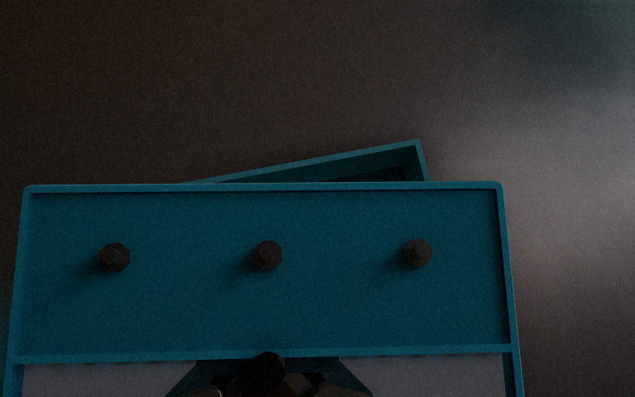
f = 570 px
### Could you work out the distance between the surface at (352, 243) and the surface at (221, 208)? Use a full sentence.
The distance of the surface at (352, 243) from the surface at (221, 208) is about 1.1 inches.

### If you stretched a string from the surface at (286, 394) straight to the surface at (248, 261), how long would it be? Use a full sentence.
The straight-line distance between the surface at (286, 394) and the surface at (248, 261) is 1.0 inches.

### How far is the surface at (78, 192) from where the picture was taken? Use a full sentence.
The z-distance from the camera to the surface at (78, 192) is 4.3 inches.

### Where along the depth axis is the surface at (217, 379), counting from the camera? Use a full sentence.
Relative to the camera, the surface at (217, 379) sits at a depth of 4.1 inches.

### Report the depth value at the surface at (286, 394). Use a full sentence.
The estimated depth of the surface at (286, 394) from the camera is 4.1 inches.

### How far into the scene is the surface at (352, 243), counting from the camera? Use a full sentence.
Along the camera's viewing axis, the surface at (352, 243) is 4.4 inches out.

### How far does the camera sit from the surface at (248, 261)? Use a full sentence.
Measured from the camera, the surface at (248, 261) is 4.3 inches away.

